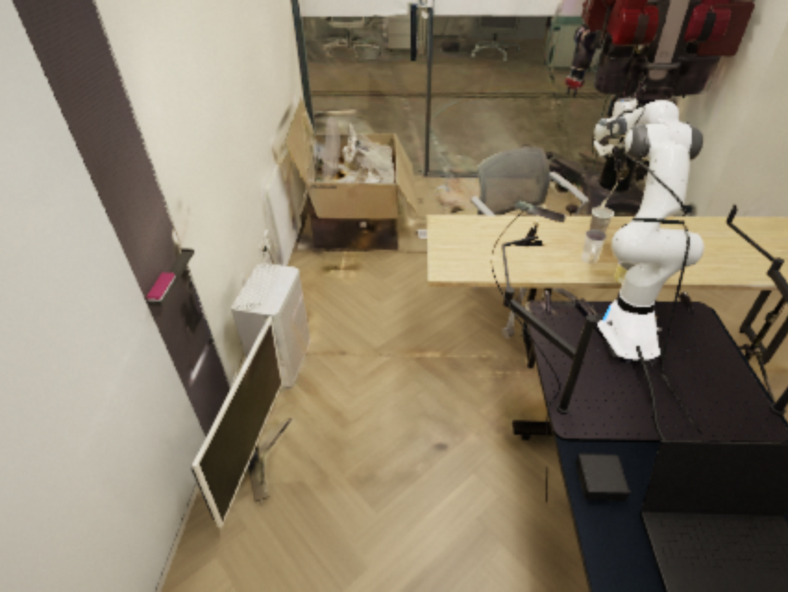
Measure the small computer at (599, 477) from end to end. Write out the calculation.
Actual size ≈ 11.5 cm
Endpoints: (579, 477), (624, 477)
Size in pixels = 624 - 579 = 45 px
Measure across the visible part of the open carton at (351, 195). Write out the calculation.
Actual size ≈ 83.1 cm
Endpoints: (351, 125), (351, 249)
Size in pixels = 249 - 125 = 124 px
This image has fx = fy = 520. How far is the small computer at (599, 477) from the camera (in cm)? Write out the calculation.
Distance from the camera = focal length · actual size / size in pixels = 520 · 11.5 / 45 = 132.9 cm
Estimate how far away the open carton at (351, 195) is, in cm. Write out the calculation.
Distance from the camera = focal length · actual size / size in pixels = 520 · 83.1 / 124 = 348.5 cm
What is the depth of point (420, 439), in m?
2.363
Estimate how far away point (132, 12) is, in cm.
163.2
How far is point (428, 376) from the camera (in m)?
2.644
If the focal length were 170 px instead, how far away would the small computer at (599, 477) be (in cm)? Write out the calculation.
Distance from the camera = focal length · actual size / size in pixels = 170 · 11.5 / 45 = 43.4 cm
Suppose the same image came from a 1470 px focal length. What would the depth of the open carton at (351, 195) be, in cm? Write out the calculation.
Distance from the camera = focal length · actual size / size in pixels = 1470 · 83.1 / 124 = 985.1 cm
